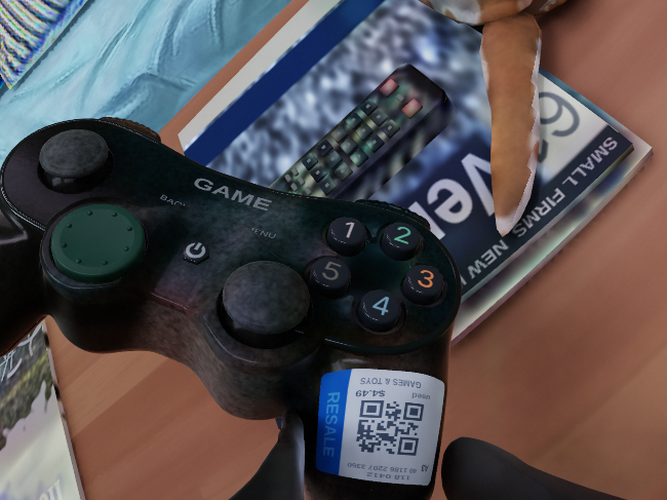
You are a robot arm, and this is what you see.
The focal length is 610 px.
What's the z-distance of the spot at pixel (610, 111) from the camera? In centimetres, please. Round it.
27
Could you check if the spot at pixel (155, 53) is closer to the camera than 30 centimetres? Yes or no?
no
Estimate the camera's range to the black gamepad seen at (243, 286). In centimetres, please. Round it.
13
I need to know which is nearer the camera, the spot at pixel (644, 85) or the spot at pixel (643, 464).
spot at pixel (643, 464)
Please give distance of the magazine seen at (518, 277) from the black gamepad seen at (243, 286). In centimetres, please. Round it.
16
